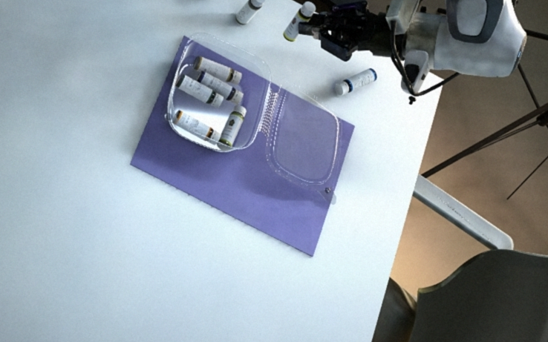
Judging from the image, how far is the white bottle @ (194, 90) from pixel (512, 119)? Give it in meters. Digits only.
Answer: 1.46
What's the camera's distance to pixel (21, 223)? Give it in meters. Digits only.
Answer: 2.07
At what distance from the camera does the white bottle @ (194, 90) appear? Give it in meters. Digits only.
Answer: 2.25
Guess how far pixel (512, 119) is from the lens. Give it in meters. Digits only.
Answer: 3.52
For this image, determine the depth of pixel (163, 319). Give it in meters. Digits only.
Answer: 2.11
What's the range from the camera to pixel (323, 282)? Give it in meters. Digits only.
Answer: 2.25
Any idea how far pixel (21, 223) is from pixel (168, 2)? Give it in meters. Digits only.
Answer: 0.48
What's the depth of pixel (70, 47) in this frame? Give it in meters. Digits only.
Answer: 2.21
